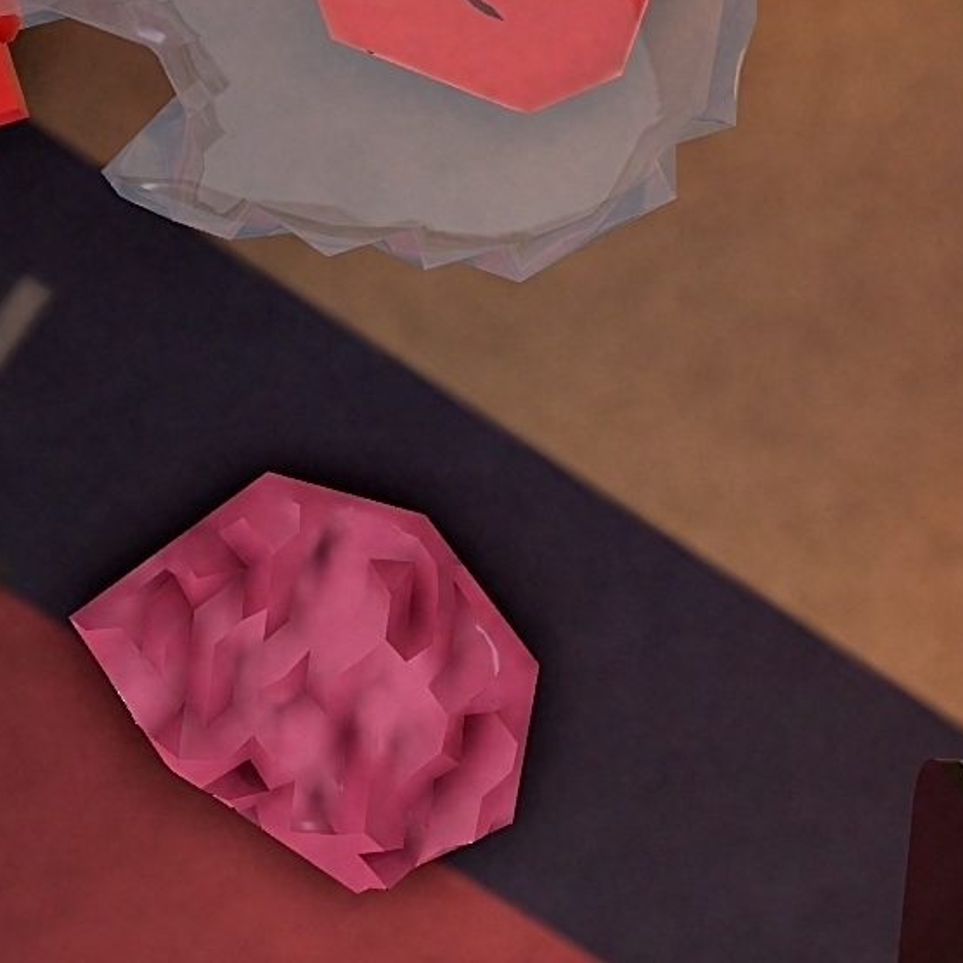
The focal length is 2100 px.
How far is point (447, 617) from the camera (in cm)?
26.5
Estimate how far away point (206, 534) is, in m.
0.264
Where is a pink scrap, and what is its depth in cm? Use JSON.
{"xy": [376, 636], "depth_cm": 26.2}
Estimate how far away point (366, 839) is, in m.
0.264
